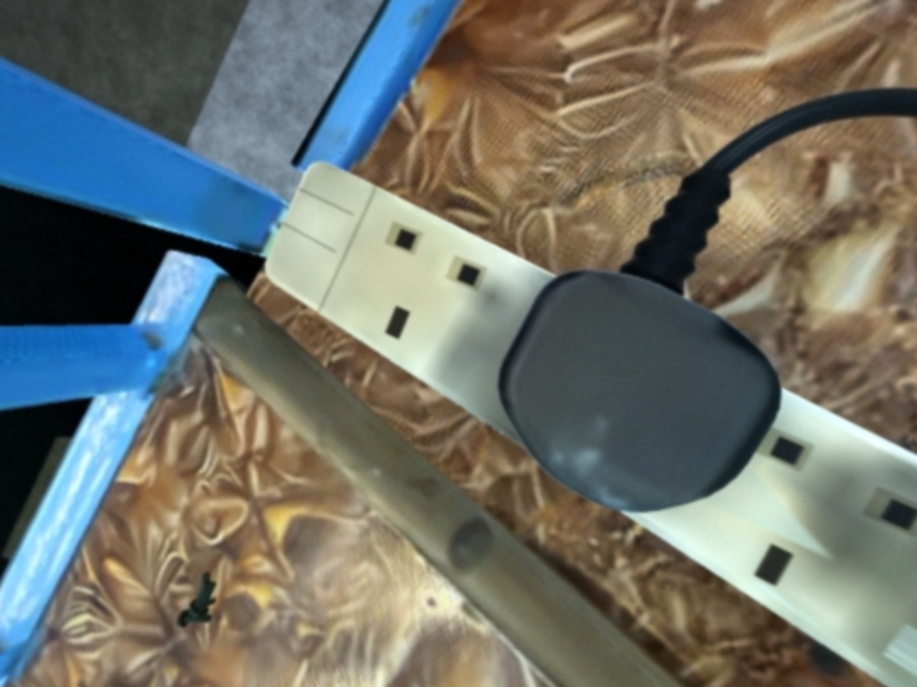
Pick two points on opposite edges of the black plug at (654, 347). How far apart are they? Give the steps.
Actual size ≈ 4.6 cm
Edge pixels: (594, 270), (745, 466)
Apparent size = √((745 - 594)² + (466 - 270)²) = 247 px
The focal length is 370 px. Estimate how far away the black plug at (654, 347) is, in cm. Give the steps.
Distance = focal length · actual size / apparent size = 370 · 4.6 / 247 = 6.9 cm
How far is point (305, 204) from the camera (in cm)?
12.4
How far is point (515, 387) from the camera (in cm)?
7.9
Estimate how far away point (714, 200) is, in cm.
7.8
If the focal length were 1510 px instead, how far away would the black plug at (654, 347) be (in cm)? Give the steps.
Distance = focal length · actual size / apparent size = 1510 · 4.6 / 247 = 28.1 cm
